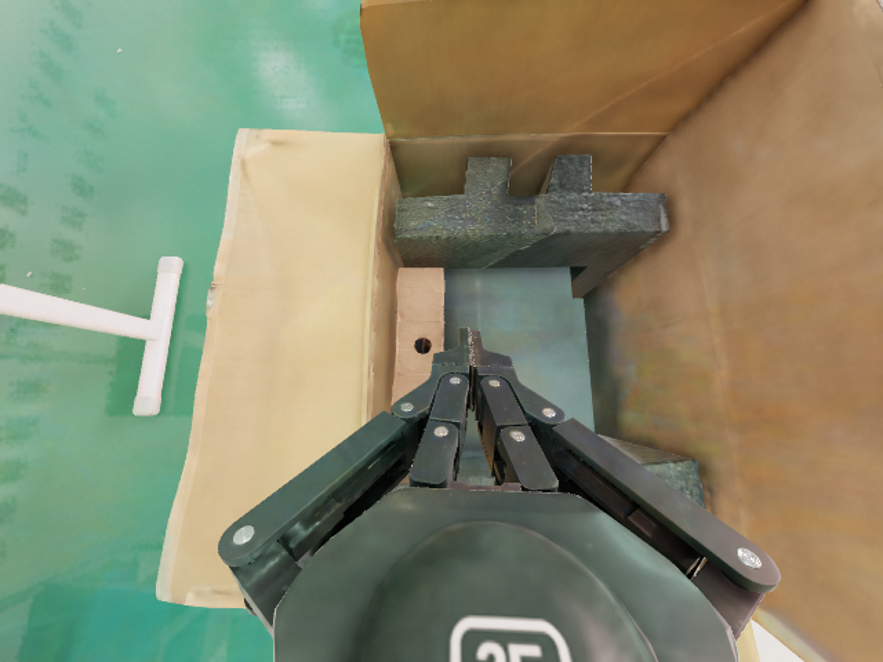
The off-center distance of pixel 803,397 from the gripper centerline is 19.5 cm right.
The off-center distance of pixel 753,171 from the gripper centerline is 19.2 cm right.
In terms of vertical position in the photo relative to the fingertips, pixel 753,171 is further up.
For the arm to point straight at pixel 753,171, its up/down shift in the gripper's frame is 8.0 cm up.
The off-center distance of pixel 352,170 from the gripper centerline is 10.0 cm left.
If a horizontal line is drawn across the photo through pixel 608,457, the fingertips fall above it.
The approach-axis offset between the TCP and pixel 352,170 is 17.6 cm.
